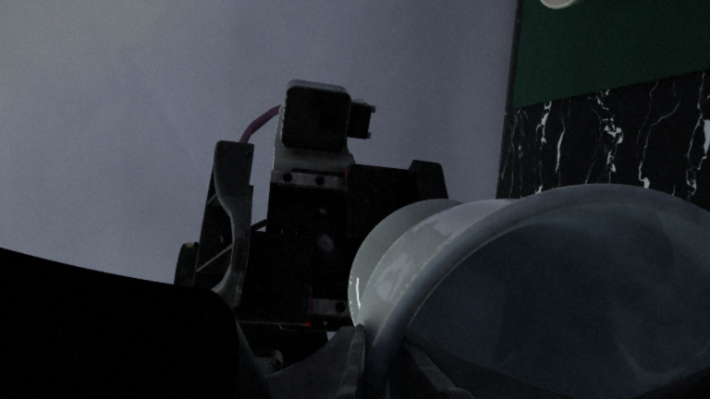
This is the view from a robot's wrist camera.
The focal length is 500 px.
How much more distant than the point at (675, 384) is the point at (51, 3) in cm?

64.2

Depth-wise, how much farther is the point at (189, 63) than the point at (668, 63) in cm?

26.9

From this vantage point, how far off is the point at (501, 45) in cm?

77.5

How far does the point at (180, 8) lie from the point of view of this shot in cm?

69.1

